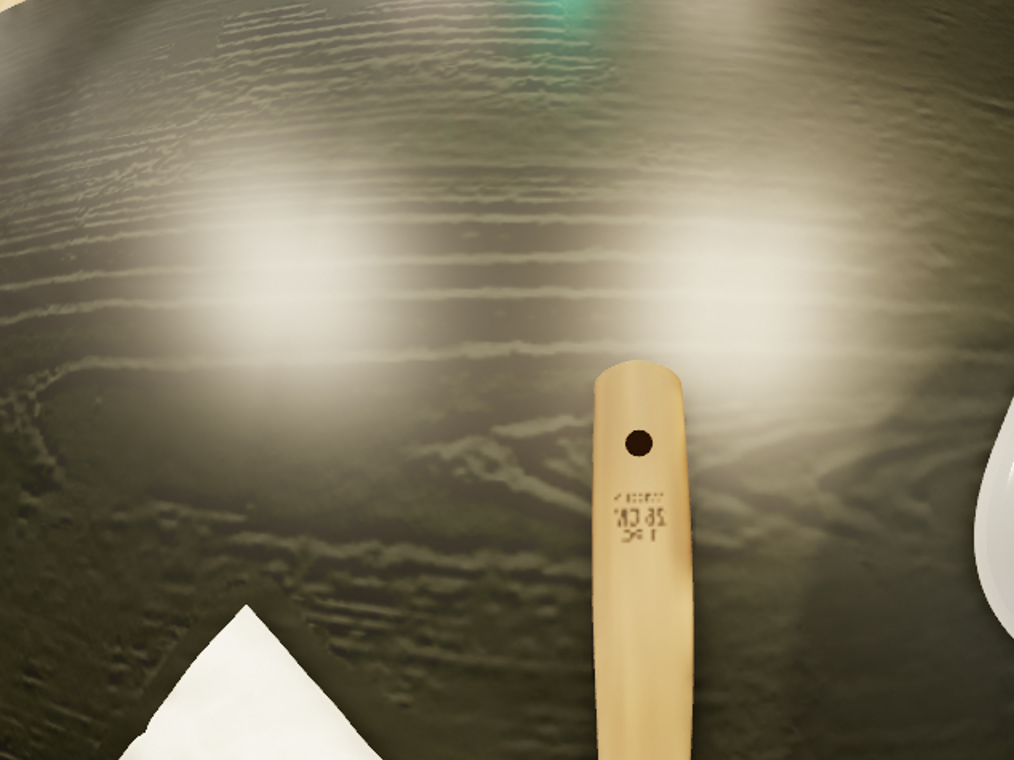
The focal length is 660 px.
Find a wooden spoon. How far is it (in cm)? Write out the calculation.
Position in the image: (622, 538)
Edge pixels: (596, 708), (692, 706)
Span in pixels = √((692 − 596)² + (708 − 706)²) = 96 px
Actual span ≈ 2.1 cm
Depth = focal length × actual span ÷ span in pixels = 660 × 2.1 ÷ 96 = 14.4 cm
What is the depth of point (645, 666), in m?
0.14
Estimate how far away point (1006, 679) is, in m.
0.14
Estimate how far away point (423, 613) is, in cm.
14.7
